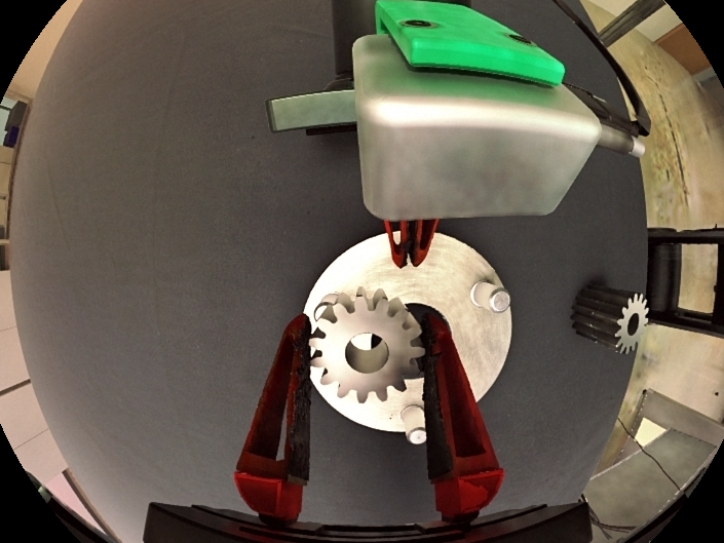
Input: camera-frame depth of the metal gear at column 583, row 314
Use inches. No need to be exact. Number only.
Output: 6
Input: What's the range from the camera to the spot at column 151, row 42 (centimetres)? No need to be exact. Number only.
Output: 15
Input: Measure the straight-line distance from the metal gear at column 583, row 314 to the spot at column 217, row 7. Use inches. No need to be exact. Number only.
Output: 17
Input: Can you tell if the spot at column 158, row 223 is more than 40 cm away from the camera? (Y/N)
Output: N
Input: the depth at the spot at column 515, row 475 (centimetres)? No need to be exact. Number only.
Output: 18
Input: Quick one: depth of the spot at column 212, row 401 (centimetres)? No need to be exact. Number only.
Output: 18
